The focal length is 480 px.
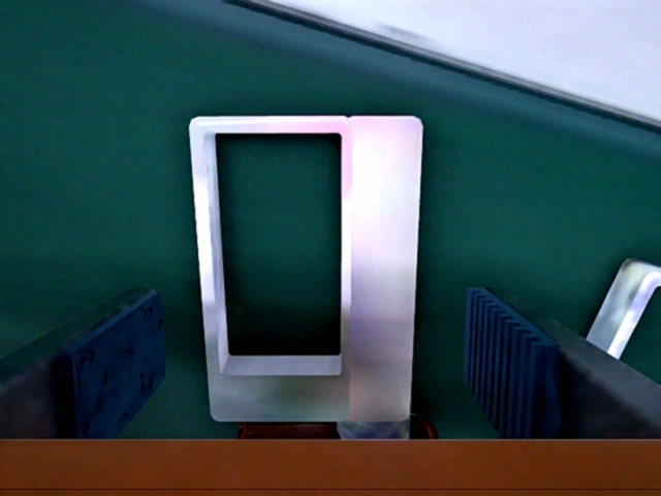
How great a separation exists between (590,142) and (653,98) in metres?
0.017

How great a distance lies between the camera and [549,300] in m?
0.149

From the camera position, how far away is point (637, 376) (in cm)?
6.7

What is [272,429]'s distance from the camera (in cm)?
15.8

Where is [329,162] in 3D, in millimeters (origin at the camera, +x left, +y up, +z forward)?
(0, 24, 136)

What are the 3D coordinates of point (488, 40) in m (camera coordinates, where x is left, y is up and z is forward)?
(-0.039, 0.051, 0.119)

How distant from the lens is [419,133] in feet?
0.392

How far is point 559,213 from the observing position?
0.460ft

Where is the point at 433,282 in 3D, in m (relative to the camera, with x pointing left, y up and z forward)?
(-0.031, -0.011, 0.147)

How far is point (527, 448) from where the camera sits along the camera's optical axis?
3.2 cm

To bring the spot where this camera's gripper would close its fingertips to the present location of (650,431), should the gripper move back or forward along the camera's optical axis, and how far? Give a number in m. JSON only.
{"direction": "back", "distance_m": 0.064}

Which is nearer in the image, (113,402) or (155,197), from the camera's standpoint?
(113,402)

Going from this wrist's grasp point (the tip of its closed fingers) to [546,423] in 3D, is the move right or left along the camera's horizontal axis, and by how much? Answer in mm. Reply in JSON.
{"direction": "right", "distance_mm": 39}

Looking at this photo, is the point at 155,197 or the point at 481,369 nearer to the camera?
the point at 481,369

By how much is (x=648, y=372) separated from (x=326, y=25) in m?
0.146

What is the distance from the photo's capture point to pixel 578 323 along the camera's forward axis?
151 mm

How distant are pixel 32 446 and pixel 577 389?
0.069 meters

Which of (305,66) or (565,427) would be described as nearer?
(565,427)

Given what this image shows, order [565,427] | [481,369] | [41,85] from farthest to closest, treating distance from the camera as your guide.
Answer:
[41,85] → [481,369] → [565,427]

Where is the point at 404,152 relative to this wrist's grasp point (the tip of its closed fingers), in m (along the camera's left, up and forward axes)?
(-0.022, 0.045, 0.001)

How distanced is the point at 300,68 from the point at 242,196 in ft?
0.127

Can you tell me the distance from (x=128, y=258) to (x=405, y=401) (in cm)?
9.2

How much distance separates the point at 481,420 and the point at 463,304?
44mm

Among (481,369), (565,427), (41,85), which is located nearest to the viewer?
(565,427)

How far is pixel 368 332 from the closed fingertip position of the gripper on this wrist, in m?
0.019

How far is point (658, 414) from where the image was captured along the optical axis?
0.185 ft

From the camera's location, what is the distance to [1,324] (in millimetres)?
152
